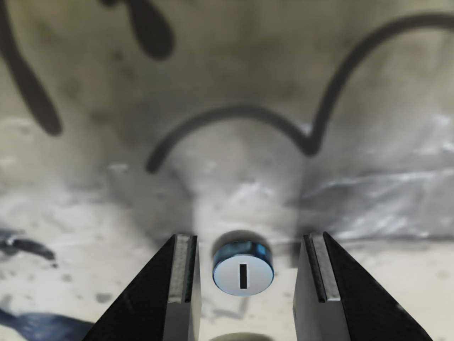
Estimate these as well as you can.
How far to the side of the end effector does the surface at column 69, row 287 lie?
left by 5.3 centimetres
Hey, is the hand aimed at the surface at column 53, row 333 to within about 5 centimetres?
no
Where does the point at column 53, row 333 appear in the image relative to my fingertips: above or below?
below
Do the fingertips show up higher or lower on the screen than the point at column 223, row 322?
higher
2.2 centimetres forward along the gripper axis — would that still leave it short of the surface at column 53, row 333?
no
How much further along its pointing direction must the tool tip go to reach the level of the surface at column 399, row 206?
1.0 centimetres
